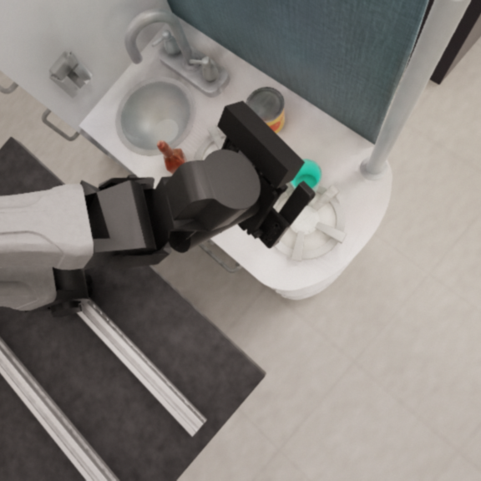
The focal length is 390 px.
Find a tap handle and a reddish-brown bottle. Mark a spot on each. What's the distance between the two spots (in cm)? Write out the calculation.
Tap handle: pixel (207, 69), depth ≈ 68.4 cm
Reddish-brown bottle: pixel (175, 161), depth ≈ 65.6 cm
Difference in the image plane ≈ 17.5 cm
Depth difference = 68.4 − 65.6 = 2.8 cm
Straight-line distance = √(difference in the image plane² + depth difference²) = √(17.5² + 2.8²) = 17.7 cm
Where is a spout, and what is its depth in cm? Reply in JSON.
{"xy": [138, 21], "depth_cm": 59.1}
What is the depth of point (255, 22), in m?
0.588
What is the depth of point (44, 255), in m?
0.314
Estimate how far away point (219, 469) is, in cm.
106.3
